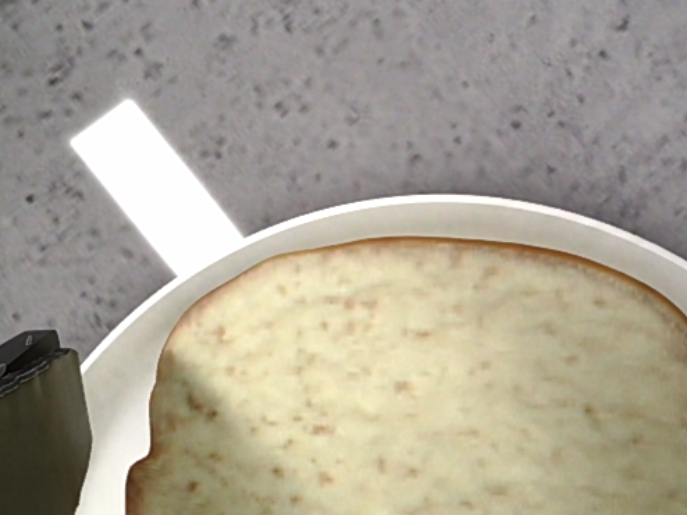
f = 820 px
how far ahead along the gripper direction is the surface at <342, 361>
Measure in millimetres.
approximately 13 millimeters
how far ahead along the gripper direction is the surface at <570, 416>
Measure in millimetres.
approximately 7 millimeters
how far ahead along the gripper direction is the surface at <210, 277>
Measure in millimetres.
approximately 40 millimeters
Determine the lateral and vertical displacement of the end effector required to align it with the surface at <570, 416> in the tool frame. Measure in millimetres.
right 27 millimeters and down 15 millimeters
